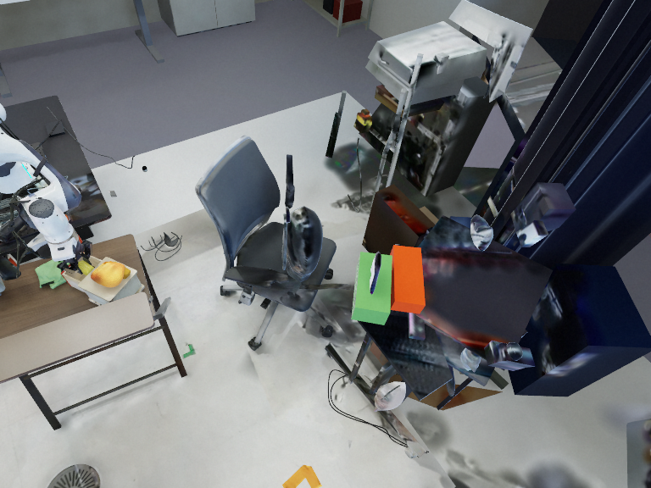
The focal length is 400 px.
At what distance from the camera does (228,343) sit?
223.9 centimetres

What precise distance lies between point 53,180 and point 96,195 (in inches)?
21.91

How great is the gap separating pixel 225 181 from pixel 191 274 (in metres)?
0.974

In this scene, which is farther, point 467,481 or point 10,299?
point 467,481

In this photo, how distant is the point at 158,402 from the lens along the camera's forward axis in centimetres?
202.1

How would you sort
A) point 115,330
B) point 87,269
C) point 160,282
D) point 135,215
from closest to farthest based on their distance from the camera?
point 115,330 < point 87,269 < point 160,282 < point 135,215

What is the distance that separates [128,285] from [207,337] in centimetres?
81.3

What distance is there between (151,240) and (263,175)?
3.681ft

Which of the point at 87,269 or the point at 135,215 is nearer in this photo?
the point at 87,269

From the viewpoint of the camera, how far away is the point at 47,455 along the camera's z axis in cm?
184.5

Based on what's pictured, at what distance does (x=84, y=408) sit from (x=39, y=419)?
0.644 ft

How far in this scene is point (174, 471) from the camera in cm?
184.8

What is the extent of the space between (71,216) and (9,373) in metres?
0.761

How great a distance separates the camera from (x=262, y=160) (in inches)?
74.77

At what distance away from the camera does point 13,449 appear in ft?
6.062

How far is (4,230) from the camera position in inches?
64.83

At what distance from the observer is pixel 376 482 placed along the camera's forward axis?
6.200 ft

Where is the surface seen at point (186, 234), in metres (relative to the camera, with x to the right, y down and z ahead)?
(-0.919, -0.065, 2.670)

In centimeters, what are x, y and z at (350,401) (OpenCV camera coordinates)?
(13.1, 82.2, 210.5)

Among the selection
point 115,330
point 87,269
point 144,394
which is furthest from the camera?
point 144,394

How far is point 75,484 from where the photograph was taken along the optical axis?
1787 mm

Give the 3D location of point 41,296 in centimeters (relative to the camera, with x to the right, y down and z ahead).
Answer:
(-109.4, 20.1, 155.4)

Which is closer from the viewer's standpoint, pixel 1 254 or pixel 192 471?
pixel 1 254
